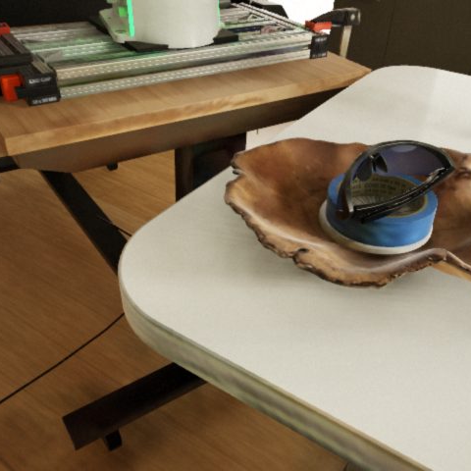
The black sunglasses @ (400, 158) measure 60 mm across.
The camera's distance to the black sunglasses @ (400, 158) comes out to 470 mm.
